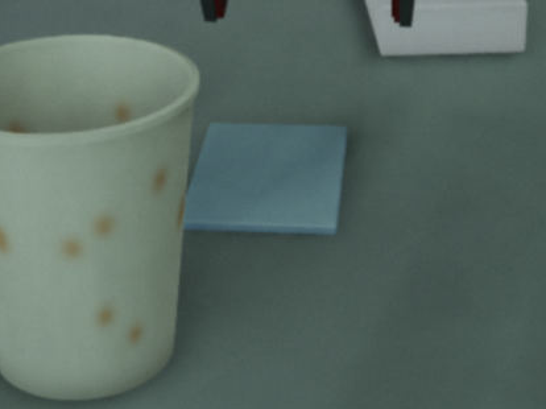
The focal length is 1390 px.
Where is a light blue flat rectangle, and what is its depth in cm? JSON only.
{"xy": [239, 164], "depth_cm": 53.0}
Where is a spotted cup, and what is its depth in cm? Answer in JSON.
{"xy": [50, 215], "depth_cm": 36.9}
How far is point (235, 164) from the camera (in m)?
0.53
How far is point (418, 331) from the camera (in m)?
0.42
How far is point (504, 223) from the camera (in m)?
0.49
